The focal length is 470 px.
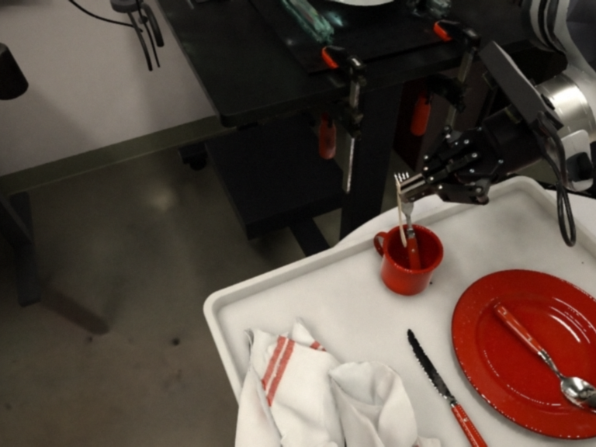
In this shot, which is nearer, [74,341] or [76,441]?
[76,441]

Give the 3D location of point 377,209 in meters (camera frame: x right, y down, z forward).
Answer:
(0.185, -0.033, 1.074)

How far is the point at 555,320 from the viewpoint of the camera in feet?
2.290

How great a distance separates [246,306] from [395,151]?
1467 mm

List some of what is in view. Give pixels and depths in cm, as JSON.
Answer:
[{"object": "knife", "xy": [465, 419], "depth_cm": 60.3}]

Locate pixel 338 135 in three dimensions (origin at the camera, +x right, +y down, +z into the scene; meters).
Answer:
(0.187, -0.401, 2.120)

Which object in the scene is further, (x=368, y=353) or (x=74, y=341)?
(x=74, y=341)

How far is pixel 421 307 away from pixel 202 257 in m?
1.115

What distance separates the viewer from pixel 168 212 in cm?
184.3

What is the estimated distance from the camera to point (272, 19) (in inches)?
31.31

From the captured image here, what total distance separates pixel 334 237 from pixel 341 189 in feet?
0.732

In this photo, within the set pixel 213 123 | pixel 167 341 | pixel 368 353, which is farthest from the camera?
pixel 213 123

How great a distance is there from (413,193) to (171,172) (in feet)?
5.130

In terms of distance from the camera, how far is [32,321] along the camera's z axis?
1554 mm

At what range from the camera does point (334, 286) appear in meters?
0.750

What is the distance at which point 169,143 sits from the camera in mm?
2075

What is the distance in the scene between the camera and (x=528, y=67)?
1696 mm

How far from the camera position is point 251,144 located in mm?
1756
